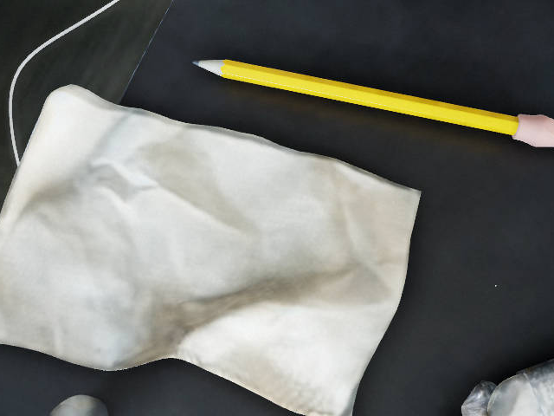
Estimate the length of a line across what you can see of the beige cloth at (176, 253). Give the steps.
Physical span ≈ 16.2 cm
Edge pixels: (3, 205), (394, 314)
Span in the image = √((394 - 3)² + (314 - 205)²) = 406 px
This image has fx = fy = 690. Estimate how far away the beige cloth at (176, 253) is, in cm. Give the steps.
Depth = focal length · physical span / span in the image = 690 · 16.2 / 406 = 27.5 cm
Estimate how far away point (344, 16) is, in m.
0.316
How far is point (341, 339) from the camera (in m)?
0.255
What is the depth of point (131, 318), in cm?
27.3
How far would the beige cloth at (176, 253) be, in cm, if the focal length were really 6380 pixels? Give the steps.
Depth = focal length · physical span / span in the image = 6380 · 16.2 / 406 = 254.6 cm
